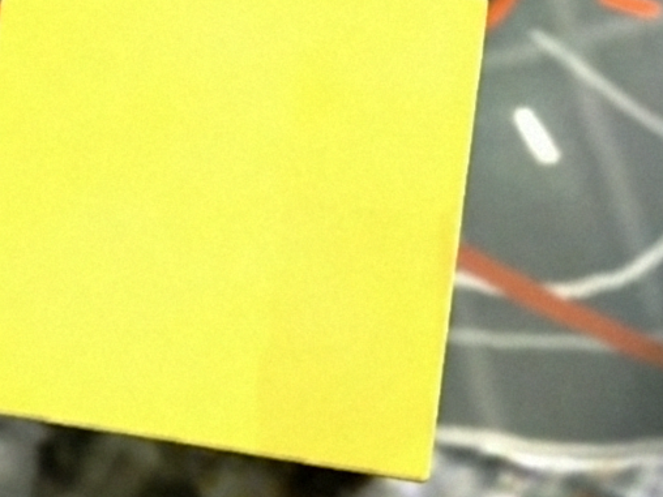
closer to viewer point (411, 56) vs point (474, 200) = point (411, 56)
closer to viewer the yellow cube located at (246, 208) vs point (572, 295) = yellow cube located at (246, 208)
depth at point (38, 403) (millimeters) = 116
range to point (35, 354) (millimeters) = 117
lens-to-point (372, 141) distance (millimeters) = 122
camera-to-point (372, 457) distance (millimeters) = 115
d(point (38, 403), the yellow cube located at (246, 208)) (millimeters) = 34
